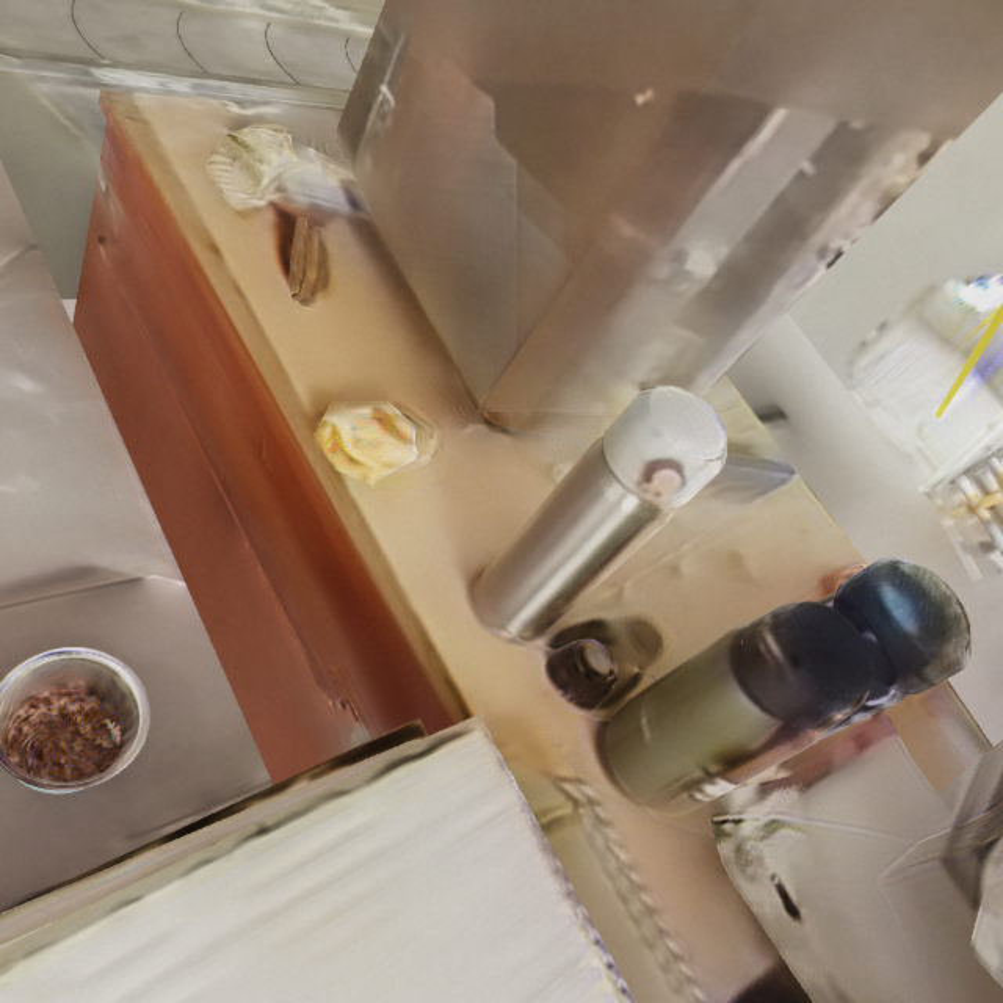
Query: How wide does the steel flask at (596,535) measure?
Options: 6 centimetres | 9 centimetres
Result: 6 centimetres
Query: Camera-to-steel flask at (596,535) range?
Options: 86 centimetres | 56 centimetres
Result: 56 centimetres
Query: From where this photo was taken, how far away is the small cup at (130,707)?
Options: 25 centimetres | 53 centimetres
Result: 53 centimetres
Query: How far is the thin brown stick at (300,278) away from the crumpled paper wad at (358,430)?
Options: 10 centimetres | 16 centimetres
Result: 16 centimetres
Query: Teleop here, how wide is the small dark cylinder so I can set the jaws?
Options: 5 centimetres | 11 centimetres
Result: 5 centimetres
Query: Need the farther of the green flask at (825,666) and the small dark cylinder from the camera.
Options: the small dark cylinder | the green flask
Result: the small dark cylinder
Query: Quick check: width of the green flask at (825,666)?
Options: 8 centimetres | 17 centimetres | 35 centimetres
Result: 8 centimetres
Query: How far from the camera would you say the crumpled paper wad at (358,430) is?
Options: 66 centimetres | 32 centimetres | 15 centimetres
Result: 66 centimetres
